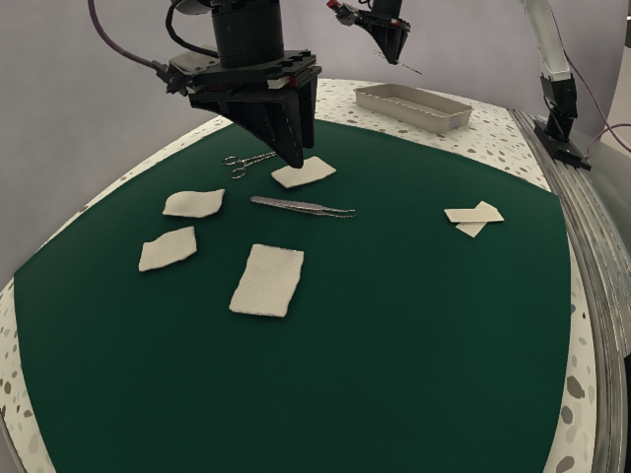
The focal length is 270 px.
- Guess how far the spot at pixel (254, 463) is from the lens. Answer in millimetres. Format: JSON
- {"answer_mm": 119}
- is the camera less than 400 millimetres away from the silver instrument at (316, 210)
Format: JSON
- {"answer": true}
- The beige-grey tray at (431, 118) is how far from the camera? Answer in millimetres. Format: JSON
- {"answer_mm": 424}
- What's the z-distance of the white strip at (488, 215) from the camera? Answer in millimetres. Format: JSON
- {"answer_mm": 262}
